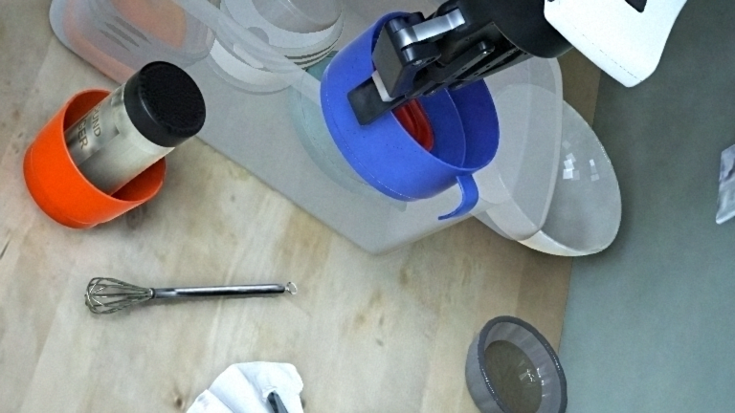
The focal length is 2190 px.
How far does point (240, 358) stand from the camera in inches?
53.28

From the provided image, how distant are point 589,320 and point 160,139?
0.446m

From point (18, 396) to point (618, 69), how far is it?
0.386 metres

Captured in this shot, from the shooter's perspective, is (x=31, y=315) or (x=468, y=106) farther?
(x=468, y=106)

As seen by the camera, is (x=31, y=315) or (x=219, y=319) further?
(x=219, y=319)

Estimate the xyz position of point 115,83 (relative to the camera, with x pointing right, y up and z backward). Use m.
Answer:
(-0.159, 0.078, -1.386)

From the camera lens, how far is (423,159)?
49.66 inches

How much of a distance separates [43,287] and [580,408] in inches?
16.68

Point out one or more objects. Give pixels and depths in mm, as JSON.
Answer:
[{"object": "small dish", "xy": [538, 377], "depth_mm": 1517}, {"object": "metal whisk", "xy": [268, 288], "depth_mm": 1387}]

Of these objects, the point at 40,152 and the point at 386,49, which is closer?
the point at 386,49

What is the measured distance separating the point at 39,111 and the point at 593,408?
43.9cm

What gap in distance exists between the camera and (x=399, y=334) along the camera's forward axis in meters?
1.465

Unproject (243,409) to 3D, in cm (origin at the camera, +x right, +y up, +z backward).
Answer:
(-7.5, -12.3, -133.0)

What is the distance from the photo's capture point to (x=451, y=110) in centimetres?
134.7

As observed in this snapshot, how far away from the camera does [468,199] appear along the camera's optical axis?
128.2 centimetres

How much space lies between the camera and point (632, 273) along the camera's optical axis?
1561 mm

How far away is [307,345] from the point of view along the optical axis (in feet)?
4.591

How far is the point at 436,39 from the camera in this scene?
1.176m
